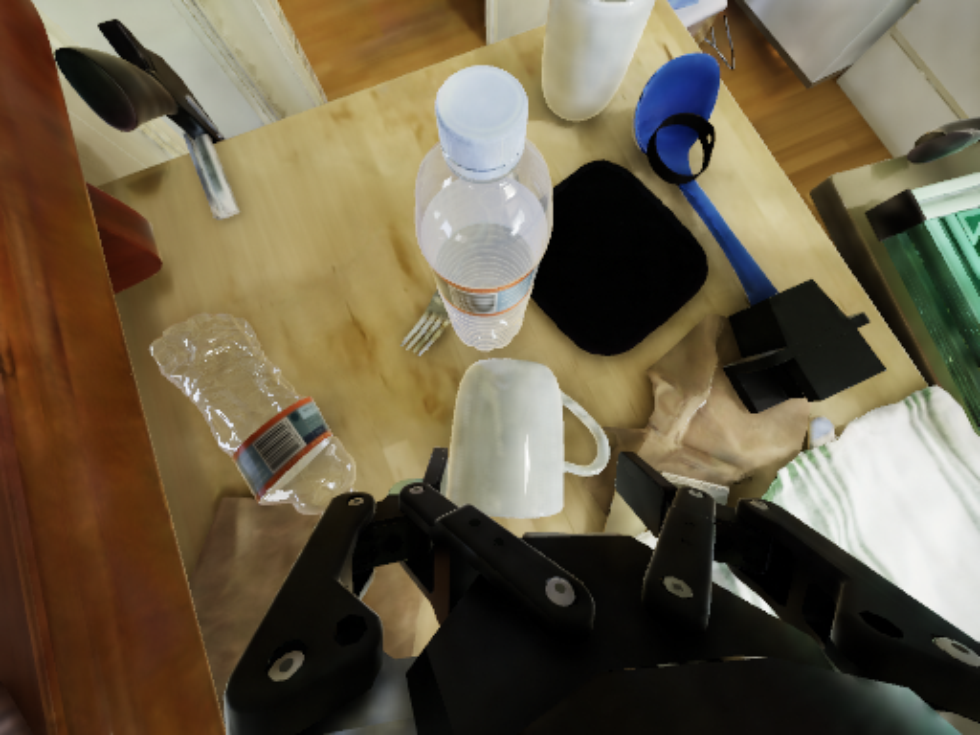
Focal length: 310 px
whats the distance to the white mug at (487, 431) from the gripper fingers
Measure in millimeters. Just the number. 36
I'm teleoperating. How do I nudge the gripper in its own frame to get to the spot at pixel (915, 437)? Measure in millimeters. right 346, down 28, forward 74
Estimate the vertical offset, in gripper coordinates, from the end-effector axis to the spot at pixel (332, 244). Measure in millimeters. up 143
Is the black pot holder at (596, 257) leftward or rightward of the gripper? right
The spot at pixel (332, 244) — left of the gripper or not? Yes.
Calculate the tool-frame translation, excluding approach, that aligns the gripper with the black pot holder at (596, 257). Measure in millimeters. right 85, up 127
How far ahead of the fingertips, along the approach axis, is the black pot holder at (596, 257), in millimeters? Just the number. 139
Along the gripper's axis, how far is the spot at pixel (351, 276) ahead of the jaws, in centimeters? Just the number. 15.6
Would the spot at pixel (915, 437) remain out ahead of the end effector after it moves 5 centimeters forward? Yes.
